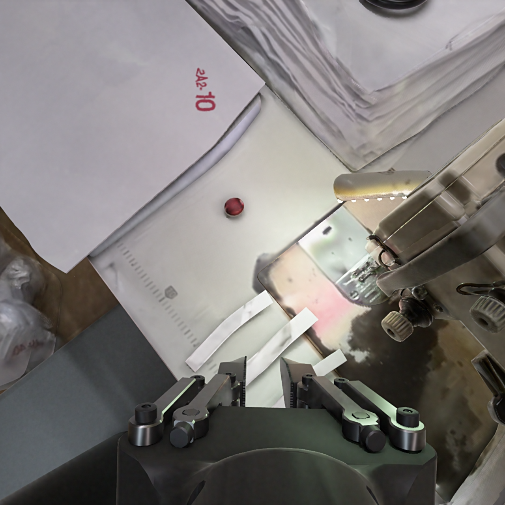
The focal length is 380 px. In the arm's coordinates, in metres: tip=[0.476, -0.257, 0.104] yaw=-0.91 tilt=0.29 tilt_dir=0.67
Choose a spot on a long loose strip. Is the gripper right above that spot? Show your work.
Long loose strip: pixel (256, 361)
Where the gripper would land: (258, 359)
Offset right in the image ≈ -0.002 m
Offset up in the image ≈ -0.001 m
Image right, in the arm's axes = (cos(yaw), sin(yaw)) = (cos(-0.91), sin(-0.91)) = (0.614, -0.790)
Image up, in the arm's axes = (-sin(yaw), cos(yaw)) = (0.790, 0.614)
Move = offset right × image right + offset up × image up = -0.002 × (0.614, -0.790) + (-0.001) × (0.790, 0.614) = (-0.002, 0.001) m
Target = tip + move = (0.476, -0.257) + (-0.002, 0.001) = (0.474, -0.256) m
Length of the move = √((-0.002)² + 0.001²) = 0.002 m
Lined up (within 0.02 m)? 0.002 < 0.02, so yes
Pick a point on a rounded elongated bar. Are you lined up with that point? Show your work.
Rounded elongated bar: pixel (390, 187)
Where the gripper would land: (258, 359)
Offset right in the image ≈ 0.096 m
Offset up in the image ≈ 0.129 m
Image right, in the arm's axes = (cos(yaw), sin(yaw)) = (cos(-0.91), sin(-0.91)) = (0.614, -0.790)
Image up, in the arm's axes = (-sin(yaw), cos(yaw)) = (0.790, 0.614)
Move = offset right × image right + offset up × image up = 0.096 × (0.614, -0.790) + 0.129 × (0.790, 0.614) = (0.161, 0.003) m
Target = tip + move = (0.476, -0.257) + (0.161, 0.003) = (0.637, -0.254) m
Length of the move = √(0.161² + 0.003²) = 0.161 m
Lined up (within 0.02 m)? 0.161 ≥ 0.02, so no
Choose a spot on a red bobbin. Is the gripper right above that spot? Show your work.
Red bobbin: pixel (238, 206)
Where the gripper would land: (258, 359)
Offset right in the image ≈ -0.023 m
Offset up in the image ≈ 0.147 m
Image right, in the arm's axes = (cos(yaw), sin(yaw)) = (cos(-0.91), sin(-0.91)) = (0.614, -0.790)
Image up, in the arm's axes = (-sin(yaw), cos(yaw)) = (0.790, 0.614)
Move = offset right × image right + offset up × image up = -0.023 × (0.614, -0.790) + 0.147 × (0.790, 0.614) = (0.102, 0.108) m
Target = tip + move = (0.476, -0.257) + (0.102, 0.108) = (0.578, -0.149) m
Length of the move = √(0.102² + 0.108²) = 0.149 m
Lined up (within 0.02 m)? 0.149 ≥ 0.02, so no
